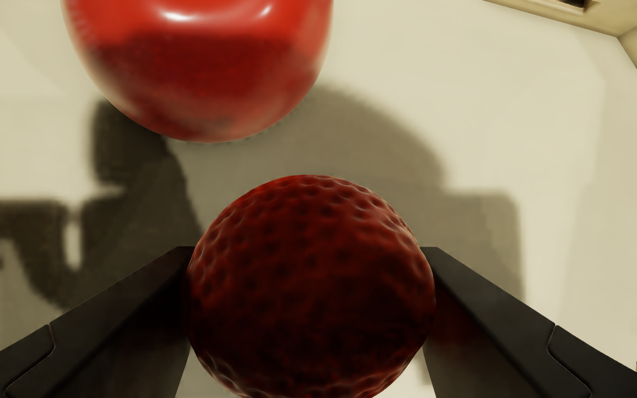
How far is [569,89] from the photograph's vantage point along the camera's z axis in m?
0.202

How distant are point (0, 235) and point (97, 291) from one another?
0.036 meters

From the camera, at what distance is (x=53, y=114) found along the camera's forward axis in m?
0.173

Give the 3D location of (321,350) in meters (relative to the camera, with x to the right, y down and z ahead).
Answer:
(0.000, 0.021, 0.072)

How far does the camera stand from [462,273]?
3.40 inches

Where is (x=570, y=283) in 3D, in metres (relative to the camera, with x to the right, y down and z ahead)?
(0.097, 0.032, 0.195)

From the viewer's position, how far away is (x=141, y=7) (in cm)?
11.1

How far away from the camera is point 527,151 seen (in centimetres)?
19.7

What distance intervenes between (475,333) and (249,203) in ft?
0.139

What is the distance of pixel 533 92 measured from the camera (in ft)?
0.655

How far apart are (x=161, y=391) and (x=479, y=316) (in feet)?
0.170

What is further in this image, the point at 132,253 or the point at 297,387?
the point at 132,253

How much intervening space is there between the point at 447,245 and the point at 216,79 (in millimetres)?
109

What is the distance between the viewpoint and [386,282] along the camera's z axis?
2.79 inches

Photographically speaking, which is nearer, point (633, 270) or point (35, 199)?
point (35, 199)

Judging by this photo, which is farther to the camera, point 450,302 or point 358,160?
point 358,160

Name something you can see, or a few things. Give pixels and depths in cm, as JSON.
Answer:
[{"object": "red strawberry", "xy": [264, 275], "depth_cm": 7.5}]

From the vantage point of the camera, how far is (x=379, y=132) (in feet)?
0.620
